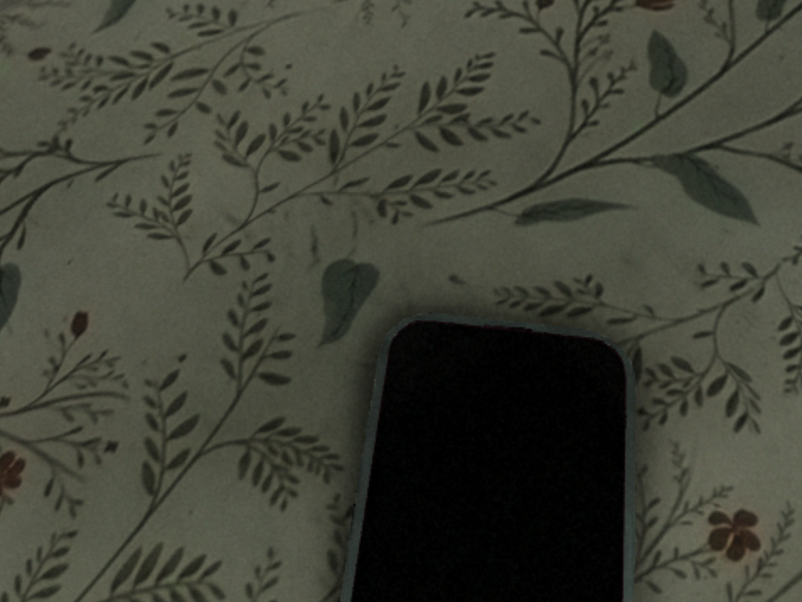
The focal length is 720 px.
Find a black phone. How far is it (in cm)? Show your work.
Position in the image: (528, 520)
Opposite edges: (364, 510), (624, 514)
Span in the image = √((624 − 364)² + (514 − 510)²) = 260 px
Real span ≈ 7.0 cm
Distance = focal length × real span / span in the image = 720 × 7.0 / 260 = 19.4 cm
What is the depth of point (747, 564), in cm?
19.6
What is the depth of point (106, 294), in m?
0.24
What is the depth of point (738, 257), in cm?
23.4
